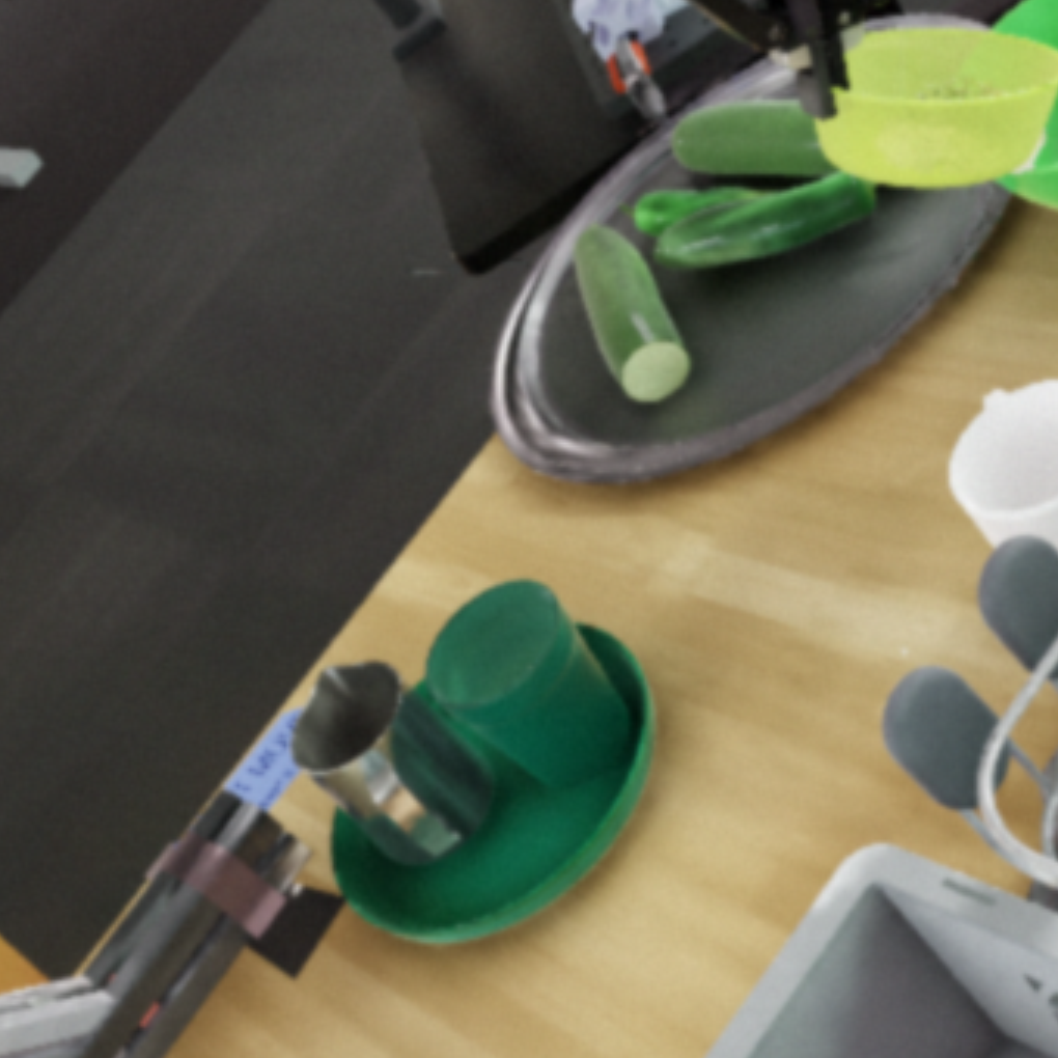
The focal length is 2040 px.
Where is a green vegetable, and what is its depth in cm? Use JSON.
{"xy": [804, 213], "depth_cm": 111.9}
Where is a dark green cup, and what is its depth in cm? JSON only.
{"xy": [561, 695], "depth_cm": 94.1}
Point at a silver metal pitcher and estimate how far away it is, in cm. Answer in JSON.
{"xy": [421, 798], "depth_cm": 97.7}
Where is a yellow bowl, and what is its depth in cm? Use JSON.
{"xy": [978, 150], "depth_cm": 91.1}
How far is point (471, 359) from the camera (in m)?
2.774
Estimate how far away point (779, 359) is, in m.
1.094
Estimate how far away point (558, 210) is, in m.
1.344
